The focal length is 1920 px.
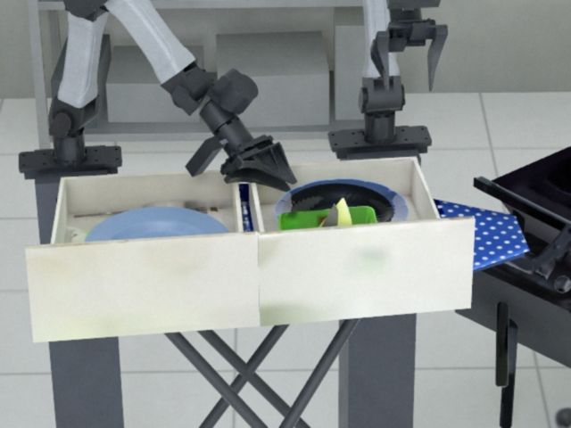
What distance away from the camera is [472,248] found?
10.594ft

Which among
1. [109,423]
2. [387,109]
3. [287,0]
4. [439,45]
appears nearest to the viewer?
[439,45]

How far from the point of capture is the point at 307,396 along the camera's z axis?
139.94 inches

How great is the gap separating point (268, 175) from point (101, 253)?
0.48 m

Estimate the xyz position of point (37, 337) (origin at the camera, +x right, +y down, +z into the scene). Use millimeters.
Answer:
(-413, 206, 3210)

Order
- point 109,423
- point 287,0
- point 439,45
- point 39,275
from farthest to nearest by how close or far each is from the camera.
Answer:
point 287,0
point 109,423
point 439,45
point 39,275

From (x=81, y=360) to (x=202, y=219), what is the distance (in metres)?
0.58

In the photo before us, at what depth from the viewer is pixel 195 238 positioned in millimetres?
3148

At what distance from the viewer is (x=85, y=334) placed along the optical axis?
3.22 m

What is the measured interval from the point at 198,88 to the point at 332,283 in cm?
49.3

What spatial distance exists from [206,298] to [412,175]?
57.2 cm

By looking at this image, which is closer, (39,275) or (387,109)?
(39,275)

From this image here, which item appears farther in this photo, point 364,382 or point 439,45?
point 364,382

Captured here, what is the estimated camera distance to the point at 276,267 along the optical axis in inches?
125.71

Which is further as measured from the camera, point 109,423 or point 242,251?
point 109,423

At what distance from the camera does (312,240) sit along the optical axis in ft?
10.42

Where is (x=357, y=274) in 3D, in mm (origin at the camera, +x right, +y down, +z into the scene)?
(120, 101, 3223)

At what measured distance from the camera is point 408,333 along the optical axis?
3.96 meters

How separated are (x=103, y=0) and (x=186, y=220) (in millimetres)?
424

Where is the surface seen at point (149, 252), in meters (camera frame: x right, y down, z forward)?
(-0.223, 0.064, 3.152)

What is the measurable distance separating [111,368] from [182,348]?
0.50 metres

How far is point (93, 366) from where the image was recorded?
12.827 ft

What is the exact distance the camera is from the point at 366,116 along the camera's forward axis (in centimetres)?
376.2
